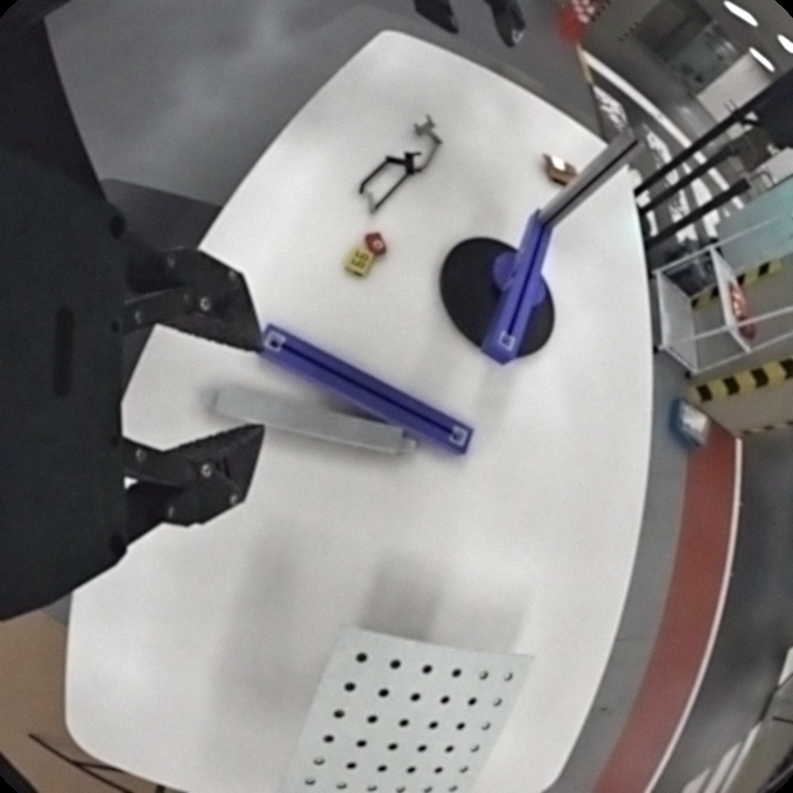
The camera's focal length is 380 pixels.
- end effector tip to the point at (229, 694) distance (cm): 27.6
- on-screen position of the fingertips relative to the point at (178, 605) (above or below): above
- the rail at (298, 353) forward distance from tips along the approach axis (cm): 11.4
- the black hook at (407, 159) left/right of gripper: right
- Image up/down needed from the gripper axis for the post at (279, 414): down
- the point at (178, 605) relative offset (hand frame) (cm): left by 10.7, down by 17.9 and forward by 3.5
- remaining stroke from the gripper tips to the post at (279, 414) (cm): 8.8
